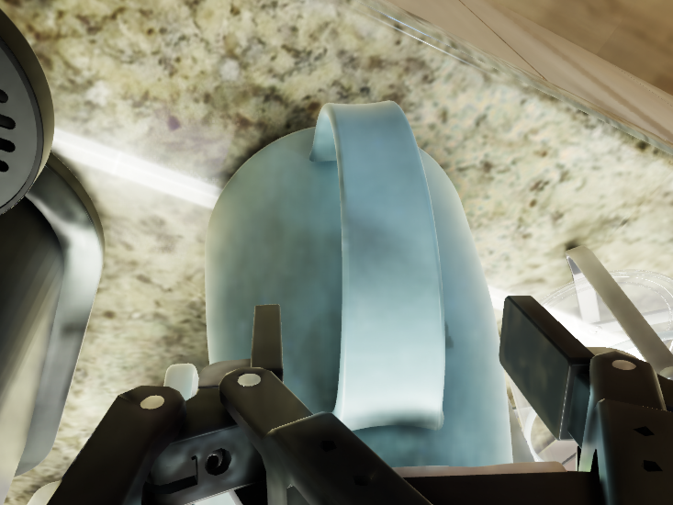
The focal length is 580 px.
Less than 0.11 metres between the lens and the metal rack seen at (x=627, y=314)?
no

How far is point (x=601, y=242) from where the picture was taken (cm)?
32.9

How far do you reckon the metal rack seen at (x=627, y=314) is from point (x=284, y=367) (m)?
0.175

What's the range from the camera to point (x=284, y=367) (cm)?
18.2

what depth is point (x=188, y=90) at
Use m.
0.250

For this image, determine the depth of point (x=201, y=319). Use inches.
13.1

